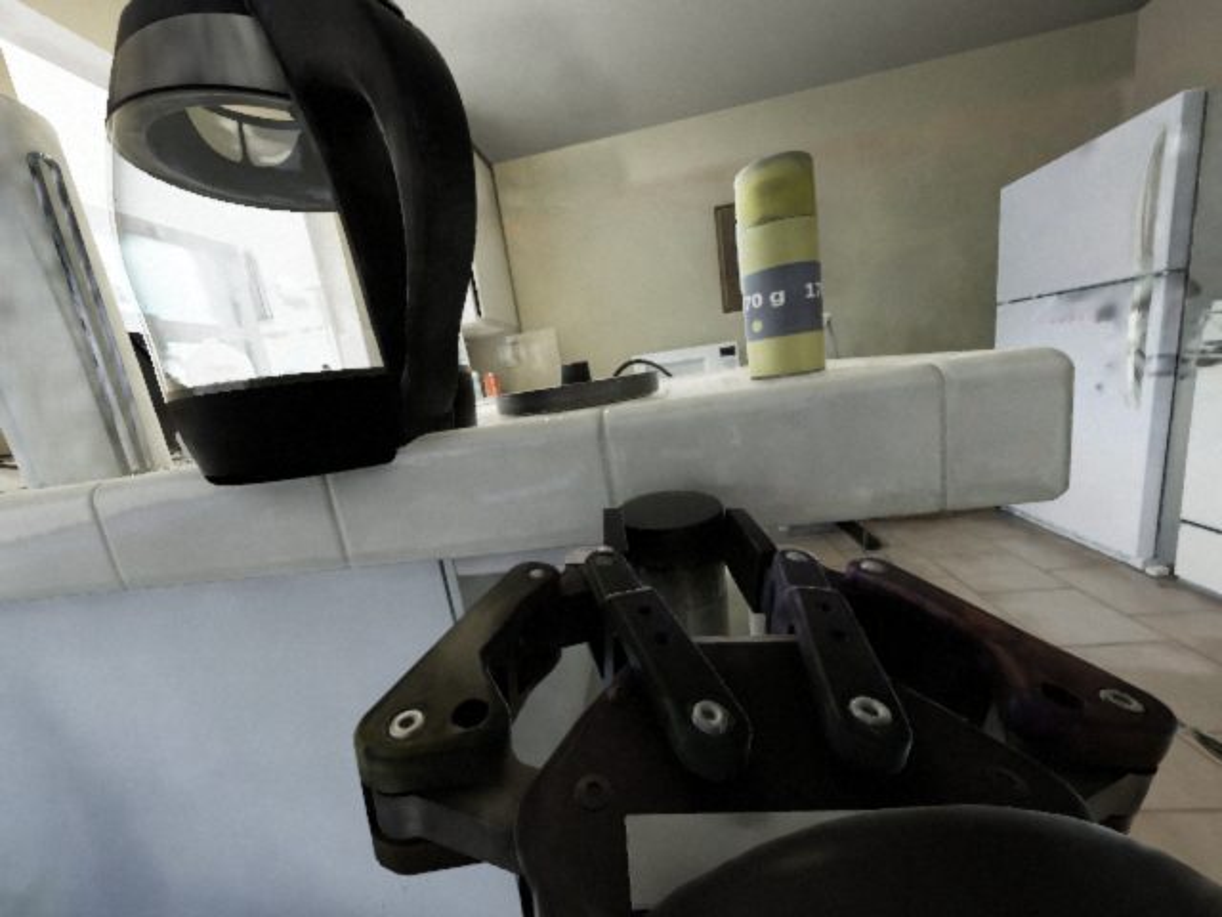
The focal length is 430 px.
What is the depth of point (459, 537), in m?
0.231
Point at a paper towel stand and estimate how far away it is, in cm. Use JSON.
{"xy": [104, 373], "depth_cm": 33.0}
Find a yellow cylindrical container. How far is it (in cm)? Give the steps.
Pixel: (768, 272)
Opposite edges: (777, 219), (790, 376)
Size in pixels = √((790 - 777)² + (376 - 219)²) = 158 px
True size ≈ 10.6 cm
Distance from the camera = focal length × true size / size in pixels = 430 × 10.6 / 158 = 28.8 cm
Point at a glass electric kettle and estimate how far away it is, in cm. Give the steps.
Pixel: (293, 186)
Opposite edges: (110, 242), (474, 242)
Size in pixels = 474 - 110 = 364 px
True size ≈ 15.9 cm
Distance from the camera = focal length × true size / size in pixels = 430 × 15.9 / 364 = 18.8 cm
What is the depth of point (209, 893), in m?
0.328
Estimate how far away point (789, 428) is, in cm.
20.0
